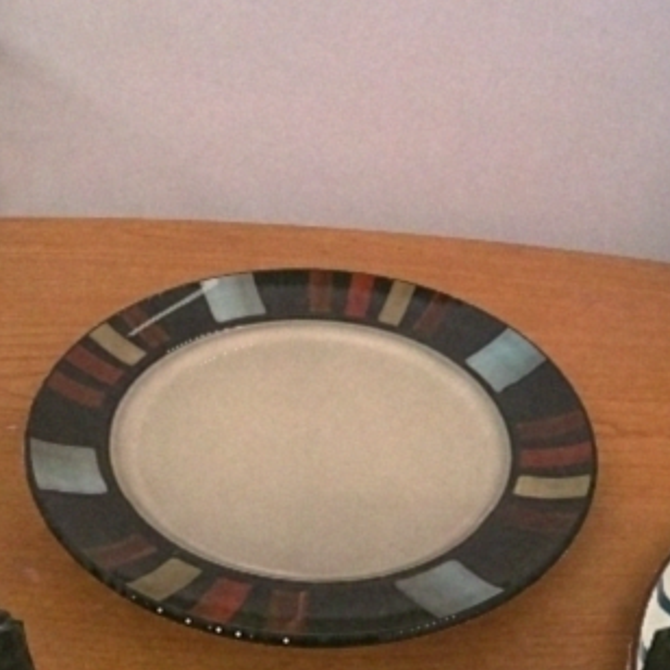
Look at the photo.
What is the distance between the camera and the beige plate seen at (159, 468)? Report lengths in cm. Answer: Approx. 26.8 cm.
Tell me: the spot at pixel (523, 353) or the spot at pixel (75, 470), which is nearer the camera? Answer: The spot at pixel (75, 470).
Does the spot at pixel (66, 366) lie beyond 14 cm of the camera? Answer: Yes.
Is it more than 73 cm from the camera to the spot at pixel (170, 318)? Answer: No.
